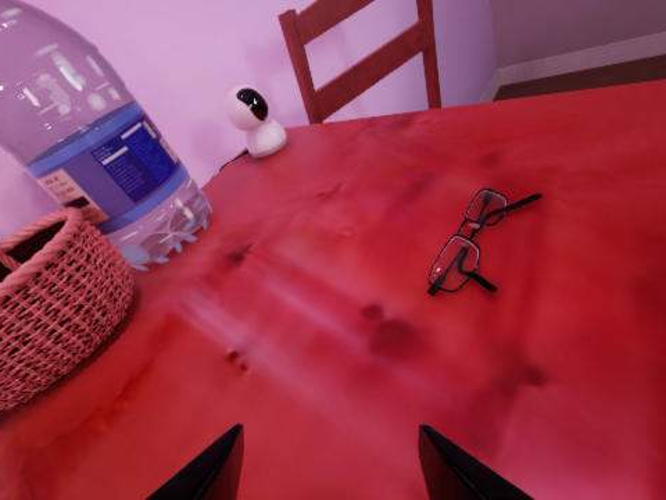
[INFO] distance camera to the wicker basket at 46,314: 34 cm
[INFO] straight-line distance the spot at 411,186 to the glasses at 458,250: 13 cm
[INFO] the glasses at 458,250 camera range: 28 cm
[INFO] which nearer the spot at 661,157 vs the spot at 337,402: the spot at 337,402
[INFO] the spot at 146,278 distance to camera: 48 cm
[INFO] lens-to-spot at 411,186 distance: 40 cm
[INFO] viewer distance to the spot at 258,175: 60 cm
